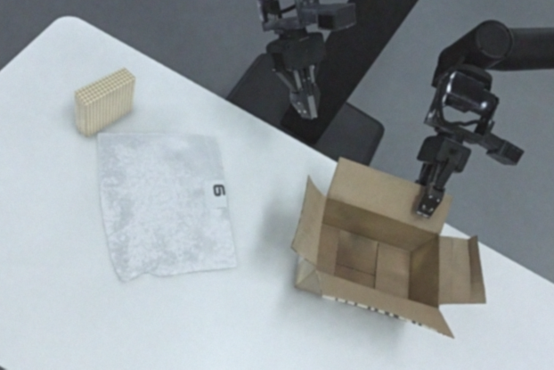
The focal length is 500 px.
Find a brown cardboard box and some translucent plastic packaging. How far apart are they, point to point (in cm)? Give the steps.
Brown cardboard box: pixel (386, 256), depth ~ 93.9 cm
Translucent plastic packaging: pixel (180, 208), depth ~ 86.8 cm
Gap across the image ~ 38.8 cm
Depth gap = 93.9 - 86.8 = 7.1 cm
Straight-line distance = sqrt(gap across the image**2 + depth gap**2) = sqrt(38.8**2 + 7.1**2) = 39.4 cm
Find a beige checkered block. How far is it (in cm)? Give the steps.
Location: (95, 101)
Edge pixels: (75, 116), (134, 87)
Size in pixels = sqrt((134 - 75)**2 + (116 - 87)**2) = 66 px
Actual size ~ 11.0 cm
Distance = focal length * actual size / size in pixels = 500 * 11.0 / 66 = 83.3 cm
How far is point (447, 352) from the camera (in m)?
0.888
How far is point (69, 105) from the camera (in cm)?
90.5
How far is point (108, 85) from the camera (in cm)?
82.7
